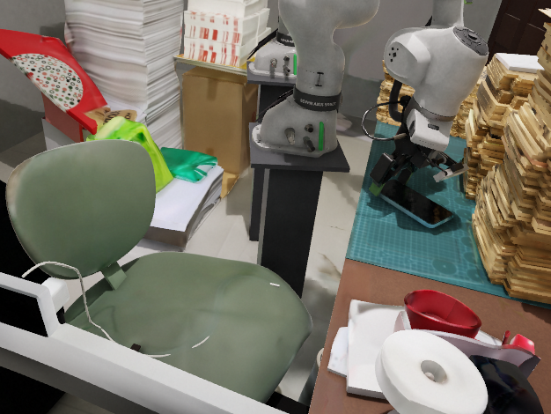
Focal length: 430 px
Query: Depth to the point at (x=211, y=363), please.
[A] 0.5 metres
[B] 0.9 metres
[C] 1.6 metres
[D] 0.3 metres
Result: B
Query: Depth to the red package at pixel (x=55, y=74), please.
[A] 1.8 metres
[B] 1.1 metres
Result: A
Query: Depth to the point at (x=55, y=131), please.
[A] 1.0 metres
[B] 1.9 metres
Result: B
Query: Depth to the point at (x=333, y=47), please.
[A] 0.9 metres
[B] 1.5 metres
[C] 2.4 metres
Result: A
